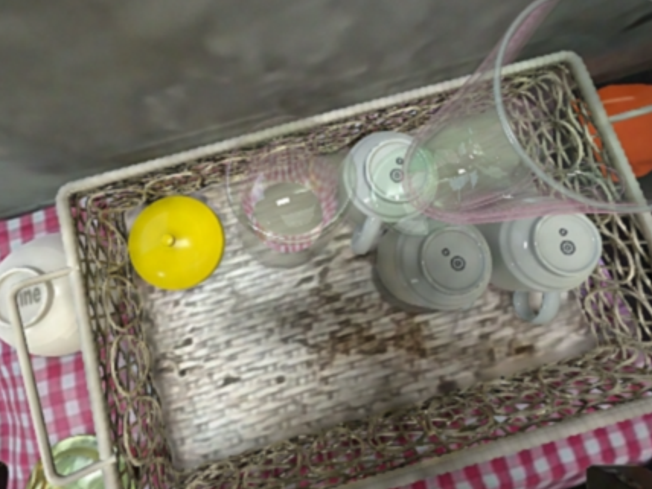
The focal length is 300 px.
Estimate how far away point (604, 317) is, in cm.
25.3
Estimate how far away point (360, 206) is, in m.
0.241
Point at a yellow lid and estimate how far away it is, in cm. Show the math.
Pixel: (180, 224)
Endpoints: (127, 242), (225, 242)
Span in the image = 225 - 127 = 98 px
Real span ≈ 8.7 cm
Depth = focal length × real span / span in the image = 300 × 8.7 / 98 = 26.6 cm
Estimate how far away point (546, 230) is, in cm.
22.5
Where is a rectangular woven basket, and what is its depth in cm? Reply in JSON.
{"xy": [322, 334], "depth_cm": 26.9}
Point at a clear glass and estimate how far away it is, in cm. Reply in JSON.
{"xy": [625, 69], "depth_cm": 11.0}
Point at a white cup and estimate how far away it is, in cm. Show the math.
Pixel: (433, 265)
Endpoints: (434, 236), (434, 308)
Span in the image = 308 - 236 = 72 px
Real span ≈ 5.7 cm
Depth = focal length × real span / span in the image = 300 × 5.7 / 72 = 23.8 cm
